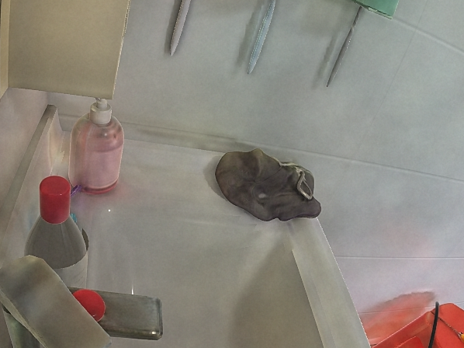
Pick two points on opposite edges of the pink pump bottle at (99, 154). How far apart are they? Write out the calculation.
True size ≈ 7.5 cm
Opposite edges: (69, 151), (121, 157)
Size in the image = √((121 − 69)² + (157 − 151)²) = 52 px
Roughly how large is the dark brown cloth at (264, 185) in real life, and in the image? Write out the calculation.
True size ≈ 19.4 cm
Opposite edges: (217, 166), (321, 209)
Size in the image = √((321 − 217)² + (209 − 166)²) = 113 px
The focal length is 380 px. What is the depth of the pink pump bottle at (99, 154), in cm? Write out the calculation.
Distance from the camera = focal length × true size ÷ size in the image = 380 × 7.5 ÷ 52 = 54.8 cm
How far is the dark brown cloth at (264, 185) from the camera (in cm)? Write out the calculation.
Distance from the camera = focal length × true size ÷ size in the image = 380 × 19.4 ÷ 113 = 65.2 cm
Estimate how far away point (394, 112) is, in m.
0.678
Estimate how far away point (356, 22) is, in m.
0.561
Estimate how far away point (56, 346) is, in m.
0.215
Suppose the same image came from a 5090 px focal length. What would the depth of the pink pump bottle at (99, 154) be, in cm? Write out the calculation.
Distance from the camera = focal length × true size ÷ size in the image = 5090 × 7.5 ÷ 52 = 734.1 cm
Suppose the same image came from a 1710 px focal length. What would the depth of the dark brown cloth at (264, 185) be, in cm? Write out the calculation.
Distance from the camera = focal length × true size ÷ size in the image = 1710 × 19.4 ÷ 113 = 293.6 cm
